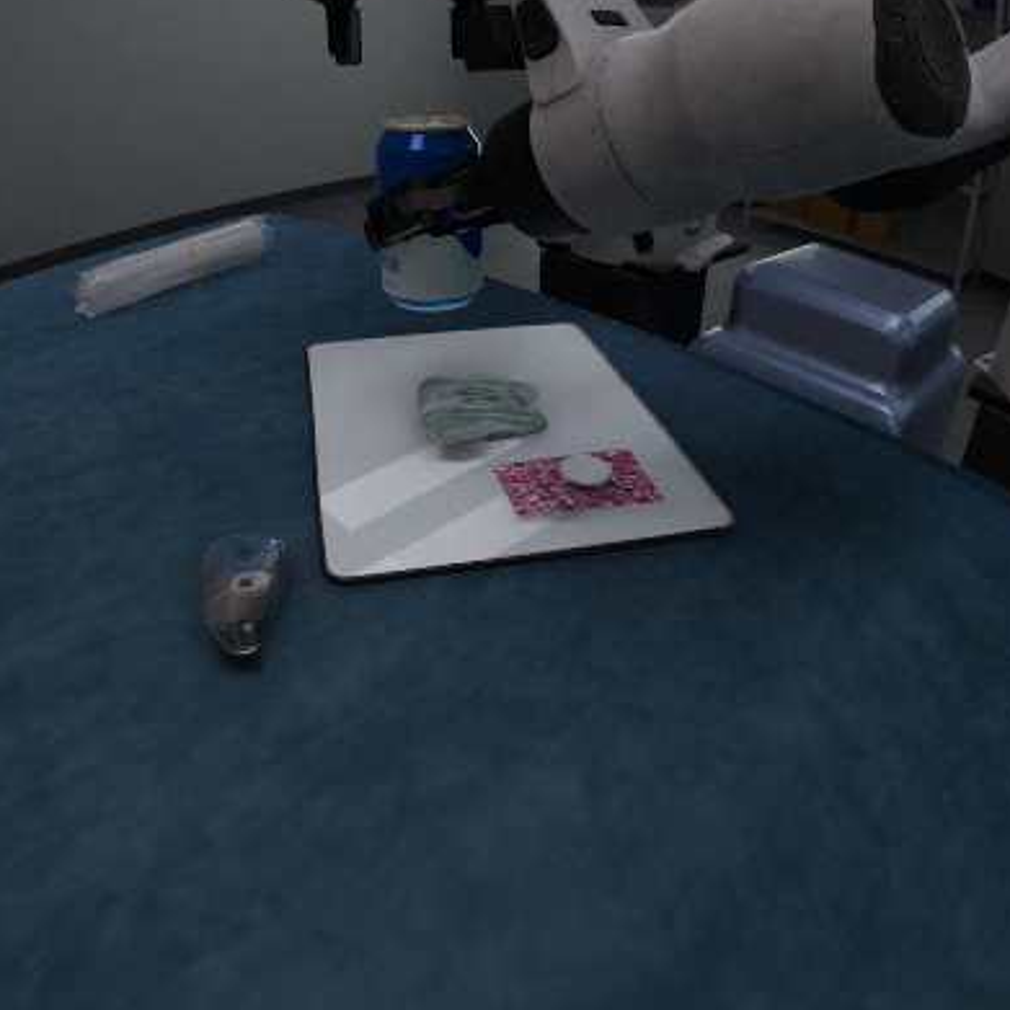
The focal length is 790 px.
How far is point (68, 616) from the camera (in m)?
0.37
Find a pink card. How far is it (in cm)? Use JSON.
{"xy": [543, 494], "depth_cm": 43.5}
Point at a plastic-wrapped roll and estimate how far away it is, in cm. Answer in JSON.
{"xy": [107, 288], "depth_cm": 71.5}
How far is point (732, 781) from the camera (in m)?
0.28
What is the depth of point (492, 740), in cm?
30.4
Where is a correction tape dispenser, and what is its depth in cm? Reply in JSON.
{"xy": [233, 597], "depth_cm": 35.7}
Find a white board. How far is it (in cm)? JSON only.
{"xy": [378, 461], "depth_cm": 47.4}
